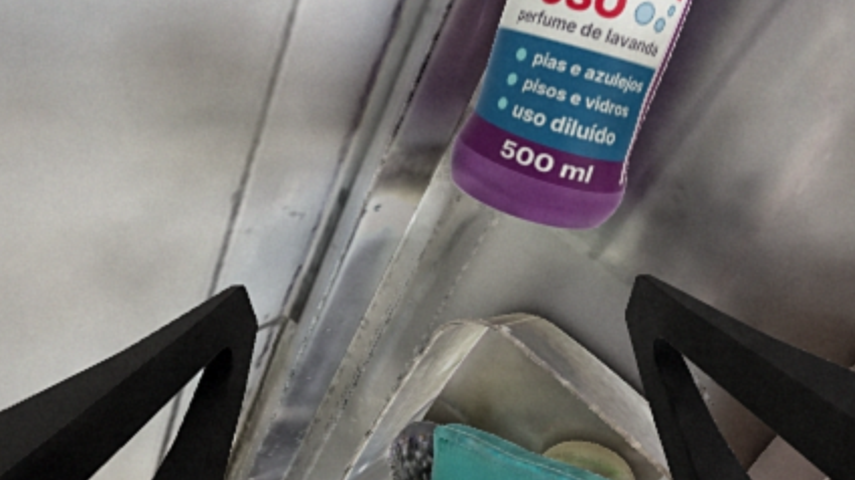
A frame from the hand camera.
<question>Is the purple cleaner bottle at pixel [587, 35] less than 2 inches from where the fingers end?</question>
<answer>no</answer>
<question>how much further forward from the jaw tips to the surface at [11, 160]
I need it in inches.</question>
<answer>1.2 inches</answer>
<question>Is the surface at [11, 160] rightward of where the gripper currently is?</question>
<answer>no</answer>
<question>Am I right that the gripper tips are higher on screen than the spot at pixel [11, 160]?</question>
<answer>no</answer>
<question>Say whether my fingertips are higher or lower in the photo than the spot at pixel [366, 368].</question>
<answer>higher</answer>
